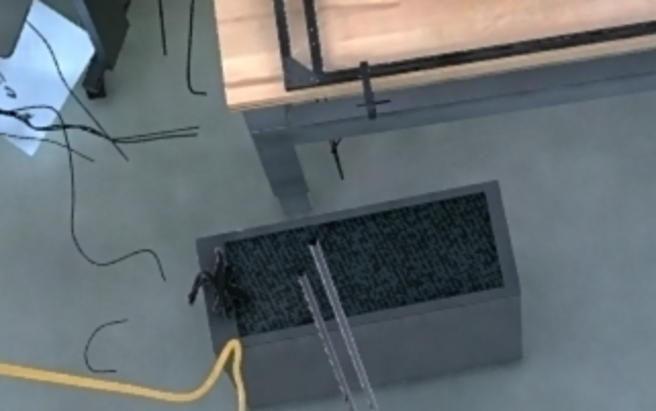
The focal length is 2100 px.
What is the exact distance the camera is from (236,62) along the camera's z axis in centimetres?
388.1

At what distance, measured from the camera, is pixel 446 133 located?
184.20 inches

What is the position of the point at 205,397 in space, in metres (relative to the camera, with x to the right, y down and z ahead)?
(-0.266, 0.417, 4.547)

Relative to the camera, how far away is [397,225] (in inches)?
160.20

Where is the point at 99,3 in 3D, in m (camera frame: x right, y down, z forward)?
(-0.481, -0.426, 4.428)

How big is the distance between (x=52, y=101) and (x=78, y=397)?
665mm

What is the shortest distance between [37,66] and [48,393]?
2.415ft

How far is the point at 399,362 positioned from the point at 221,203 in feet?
1.979

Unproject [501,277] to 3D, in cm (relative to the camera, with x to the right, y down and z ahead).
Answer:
(33.1, 13.6, 401.8)

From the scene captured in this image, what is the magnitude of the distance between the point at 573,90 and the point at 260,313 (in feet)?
2.461

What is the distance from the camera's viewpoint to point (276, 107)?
4021mm

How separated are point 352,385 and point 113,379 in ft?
1.750

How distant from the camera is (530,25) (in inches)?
151.49

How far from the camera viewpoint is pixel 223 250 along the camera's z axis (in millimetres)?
4088

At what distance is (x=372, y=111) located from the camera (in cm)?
383.7

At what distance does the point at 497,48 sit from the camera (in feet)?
12.530

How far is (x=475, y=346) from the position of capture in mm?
4330
